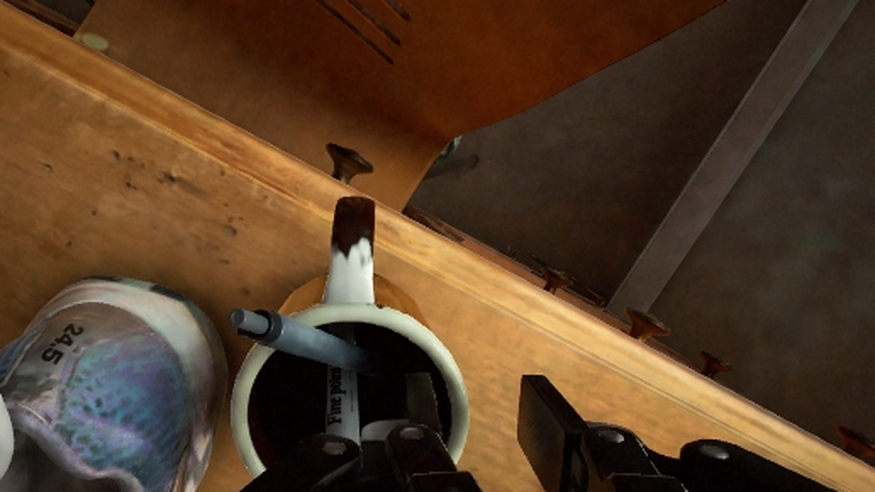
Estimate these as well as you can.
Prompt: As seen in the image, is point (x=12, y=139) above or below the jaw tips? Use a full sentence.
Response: Point (x=12, y=139) appears above the jaw tips in the image.

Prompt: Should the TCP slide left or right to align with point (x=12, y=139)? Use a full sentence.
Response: Relative to the end effector, point (x=12, y=139) falls on the left.

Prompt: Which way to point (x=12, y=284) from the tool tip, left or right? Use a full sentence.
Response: To center on point (x=12, y=284), the arm must translate left.

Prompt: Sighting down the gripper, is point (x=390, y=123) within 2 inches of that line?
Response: No.

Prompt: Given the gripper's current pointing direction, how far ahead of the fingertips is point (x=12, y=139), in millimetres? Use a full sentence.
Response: In the pointing direction, the distance still to close between the jaws and point (x=12, y=139) is 89 millimetres.

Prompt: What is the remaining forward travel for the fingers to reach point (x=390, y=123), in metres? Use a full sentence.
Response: The gripper's remaining advance to be level with point (x=390, y=123) is 0.422 metres.

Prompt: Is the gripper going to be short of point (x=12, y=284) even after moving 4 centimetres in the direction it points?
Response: Yes.

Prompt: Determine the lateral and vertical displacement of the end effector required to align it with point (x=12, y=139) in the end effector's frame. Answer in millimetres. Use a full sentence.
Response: The sideways and vertical offset from the gripper's axis to point (x=12, y=139) is 178 millimetres left and 78 millimetres up.

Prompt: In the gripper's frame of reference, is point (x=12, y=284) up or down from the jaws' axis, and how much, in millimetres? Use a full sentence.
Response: The up/down offset of point (x=12, y=284) from the tool axis, in the tool frame, is 17 millimetres up.

